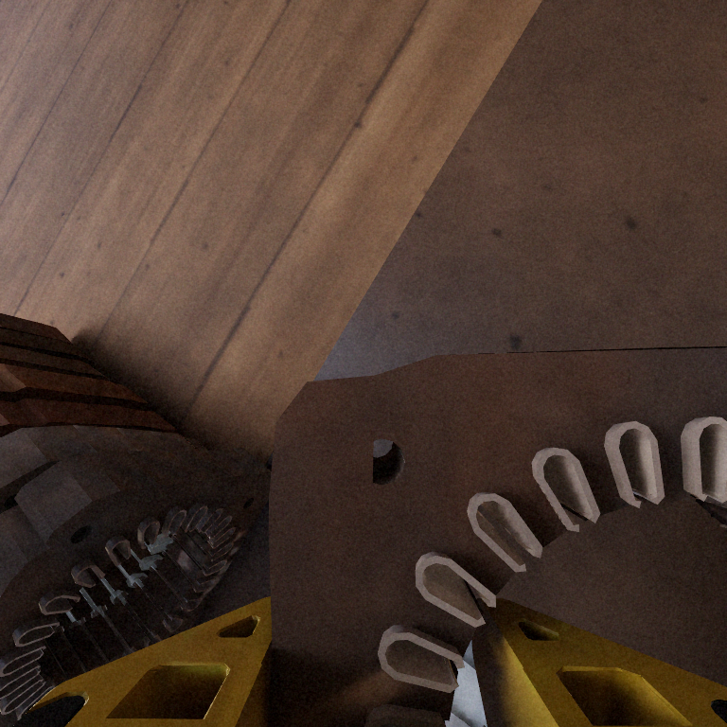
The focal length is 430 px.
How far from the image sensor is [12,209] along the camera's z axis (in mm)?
408

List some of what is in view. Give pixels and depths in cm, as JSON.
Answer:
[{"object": "brown stator", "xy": [579, 420], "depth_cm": 6.6}]

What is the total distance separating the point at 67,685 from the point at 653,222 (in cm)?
23.6

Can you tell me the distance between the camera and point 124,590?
9.21 inches

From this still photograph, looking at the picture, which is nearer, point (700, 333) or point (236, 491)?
point (700, 333)

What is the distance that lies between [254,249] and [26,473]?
0.175 metres

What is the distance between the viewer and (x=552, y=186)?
0.687 feet

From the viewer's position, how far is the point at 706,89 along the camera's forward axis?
7.49 inches

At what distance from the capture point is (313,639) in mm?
64

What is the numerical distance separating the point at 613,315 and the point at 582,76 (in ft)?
0.403

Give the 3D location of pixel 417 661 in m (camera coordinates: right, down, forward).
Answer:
(0.008, 0.044, 0.064)

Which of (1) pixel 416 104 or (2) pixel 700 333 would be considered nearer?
(2) pixel 700 333

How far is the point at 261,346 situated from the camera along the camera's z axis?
0.264 m

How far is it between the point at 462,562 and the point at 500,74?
25.4 cm

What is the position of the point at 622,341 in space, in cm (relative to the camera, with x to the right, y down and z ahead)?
(11.1, -1.0, 18.6)

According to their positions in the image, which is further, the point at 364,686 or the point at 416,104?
the point at 416,104

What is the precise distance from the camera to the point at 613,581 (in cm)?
17.2

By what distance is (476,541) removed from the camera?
2.56 inches
